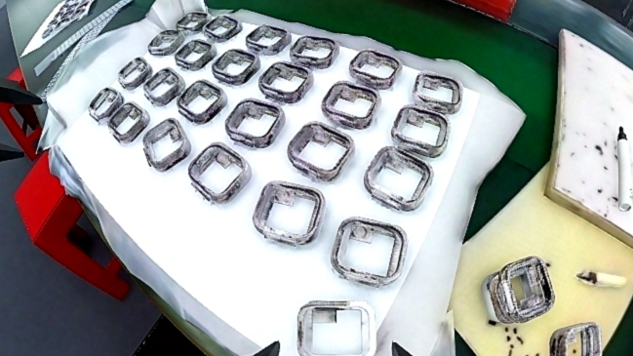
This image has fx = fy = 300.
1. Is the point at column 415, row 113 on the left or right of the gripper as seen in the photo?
The point at column 415, row 113? right.
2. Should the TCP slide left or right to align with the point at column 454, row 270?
Confirmed: right.
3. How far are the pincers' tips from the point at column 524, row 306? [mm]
The fingertips are 161 mm from the point at column 524, row 306.
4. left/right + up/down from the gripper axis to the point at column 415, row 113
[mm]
To center the point at column 415, row 113 on the tool axis, the gripper moves 70 mm to the right and 155 mm up.
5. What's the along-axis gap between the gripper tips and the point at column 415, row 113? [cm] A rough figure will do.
11 cm along the approach axis.
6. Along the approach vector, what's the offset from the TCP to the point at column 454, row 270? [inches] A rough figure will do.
Estimated 3 in.
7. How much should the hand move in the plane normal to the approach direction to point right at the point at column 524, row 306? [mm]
To line the gripper up with the point at column 524, row 306 in its own frame, it should move 152 mm to the right and 13 mm down.
